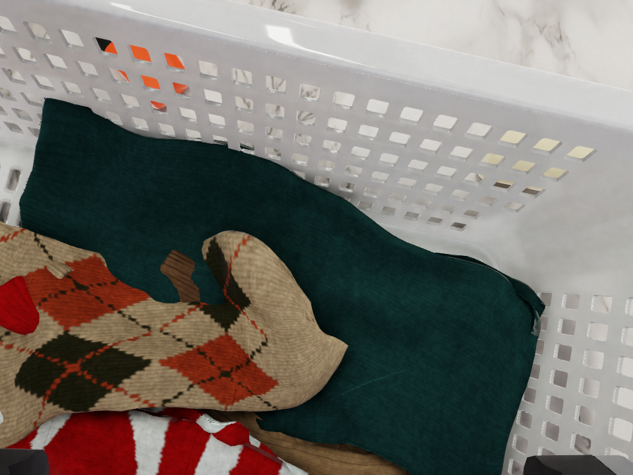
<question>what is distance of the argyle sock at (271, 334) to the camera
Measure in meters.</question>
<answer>It's 0.197 meters away.</answer>
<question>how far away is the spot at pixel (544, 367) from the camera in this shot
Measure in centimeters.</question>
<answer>It's roughly 19.6 centimeters from the lens.</answer>
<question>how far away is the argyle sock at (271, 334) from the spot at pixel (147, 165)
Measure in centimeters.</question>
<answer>It comes to 8.4 centimeters.</answer>
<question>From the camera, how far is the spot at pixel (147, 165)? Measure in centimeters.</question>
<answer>Depth: 20.2 centimeters.</answer>
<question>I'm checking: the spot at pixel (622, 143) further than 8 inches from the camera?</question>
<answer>no</answer>
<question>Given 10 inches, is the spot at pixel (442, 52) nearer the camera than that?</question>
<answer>yes</answer>
